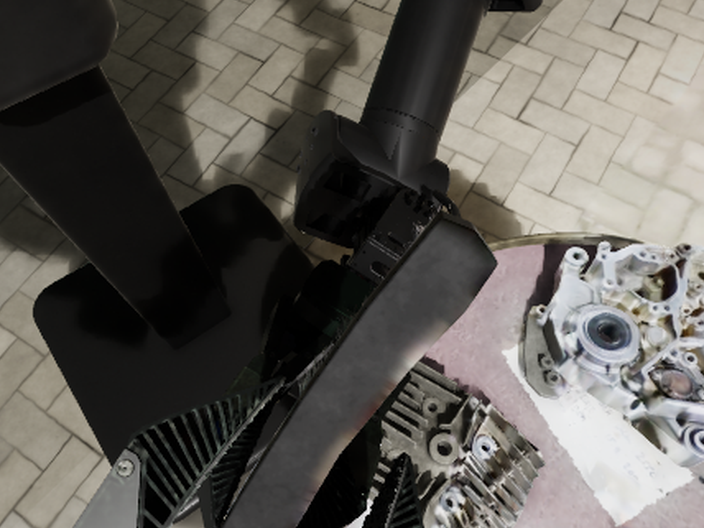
<question>Range to the aluminium crankcase at x=683, y=333, in centimetres? Reply in plain English.</question>
<answer>That's 51.0 cm.</answer>
<question>How far is it from the brush at x=257, y=523 over to the aluminium crankcase at x=683, y=333, in centimetres? Reply in plain English.</question>
<answer>I get 45.6 cm.</answer>
<question>What's the depth to the brush at x=257, y=523, in centimetres? Reply in plain English.</question>
<answer>The brush at x=257, y=523 sits about 21.9 cm away.</answer>
<question>What distance is pixel x=209, y=344 from the camera at, in centimetres? Reply in plain English.</question>
<answer>117.4 cm.</answer>
<question>Identify whichever of pixel x=648, y=385 and pixel x=199, y=83 lies farther from the camera. Reply in plain English.</question>
<answer>I'd go with pixel x=199, y=83.</answer>
